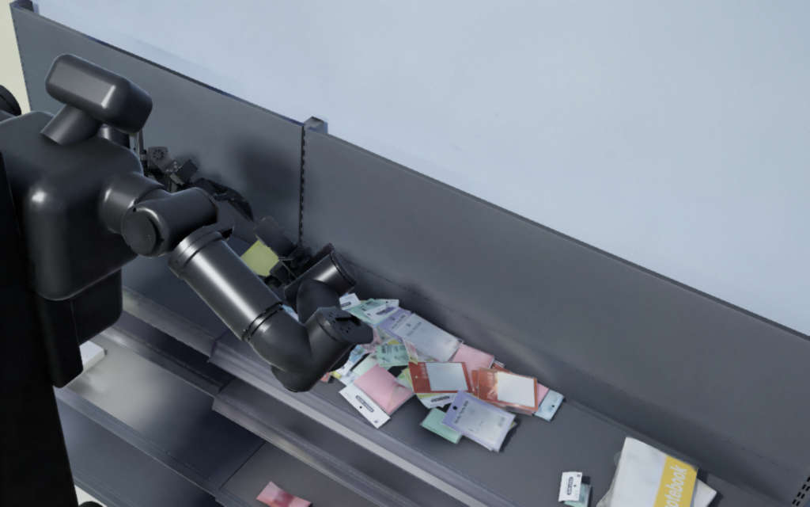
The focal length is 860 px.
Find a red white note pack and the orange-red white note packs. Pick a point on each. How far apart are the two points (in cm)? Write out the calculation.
Red white note pack: pixel (439, 379), depth ≈ 179.2 cm
Orange-red white note packs: pixel (512, 389), depth ≈ 180.4 cm
Gap in the image plane ≈ 15.5 cm
Depth gap = 180.4 - 179.2 = 1.2 cm
Distance = sqrt(gap in the image plane^2 + depth gap^2) = sqrt(15.5^2 + 1.2^2) = 15.5 cm
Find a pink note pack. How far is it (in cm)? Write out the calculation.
Location: (359, 390)
Edge pixels: (359, 375), (395, 411)
Apparent span = sqrt((395 - 359)^2 + (411 - 375)^2) = 51 px
Physical span ≈ 10.7 cm
Depth = focal length * physical span / apparent span = 860 * 10.7 / 51 = 180.4 cm
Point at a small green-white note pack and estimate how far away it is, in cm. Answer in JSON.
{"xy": [570, 480], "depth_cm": 164.2}
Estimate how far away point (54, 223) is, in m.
1.275
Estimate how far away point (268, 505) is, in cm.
214.0
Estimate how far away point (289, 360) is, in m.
1.279
